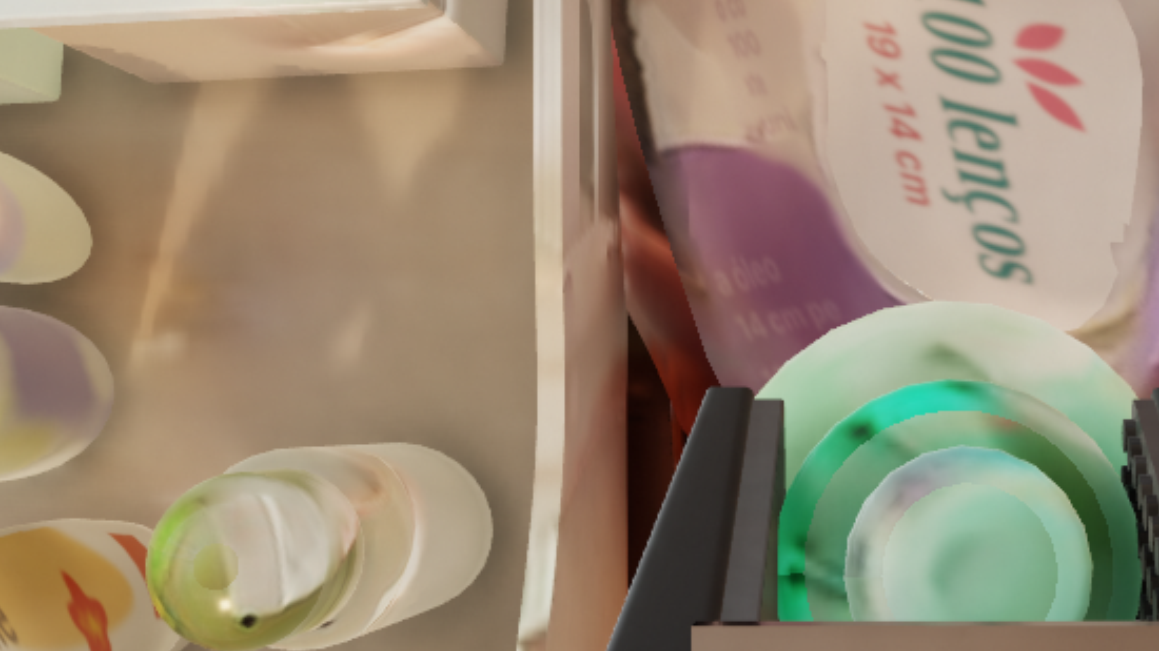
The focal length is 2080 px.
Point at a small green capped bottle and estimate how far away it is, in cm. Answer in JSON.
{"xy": [401, 506], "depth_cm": 38.0}
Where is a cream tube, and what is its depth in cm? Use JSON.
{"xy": [83, 590], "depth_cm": 40.2}
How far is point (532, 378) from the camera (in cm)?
46.0
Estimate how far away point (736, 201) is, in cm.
44.7
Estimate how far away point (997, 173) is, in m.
0.44
